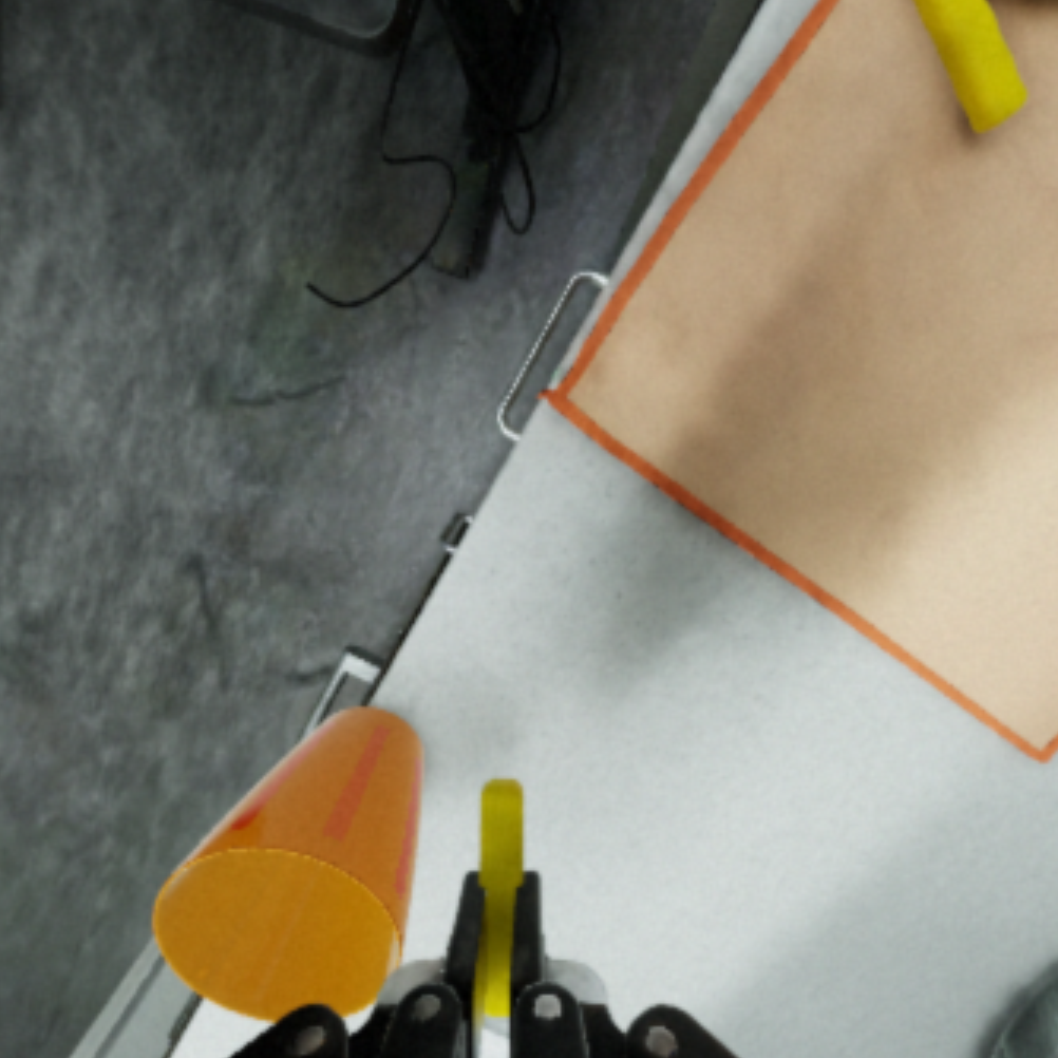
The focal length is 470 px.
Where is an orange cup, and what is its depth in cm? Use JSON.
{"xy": [264, 891], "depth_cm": 18.4}
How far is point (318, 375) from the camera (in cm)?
102.7
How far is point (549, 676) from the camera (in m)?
0.210
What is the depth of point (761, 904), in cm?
24.5
